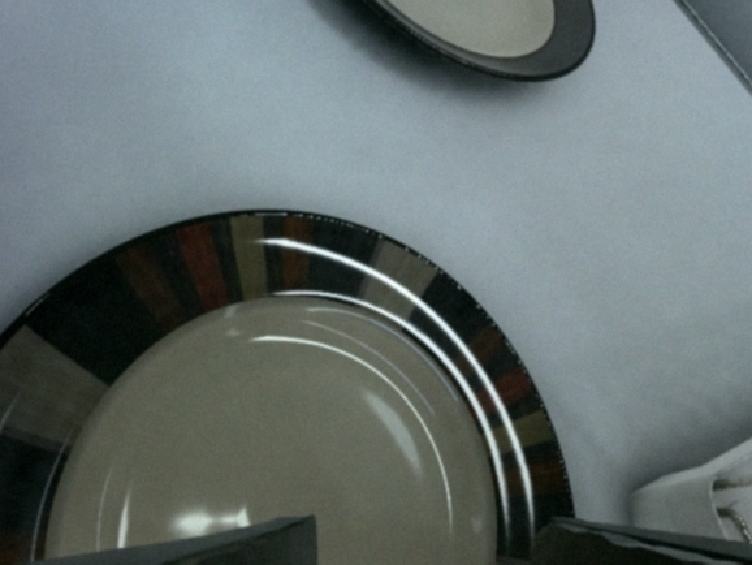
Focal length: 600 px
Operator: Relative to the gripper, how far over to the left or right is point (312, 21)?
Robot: left: 5.6 centimetres
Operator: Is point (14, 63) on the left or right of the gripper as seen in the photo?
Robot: left
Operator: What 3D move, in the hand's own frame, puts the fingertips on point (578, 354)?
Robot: right: 9.1 centimetres, down: 10.9 centimetres, forward: 22.4 centimetres
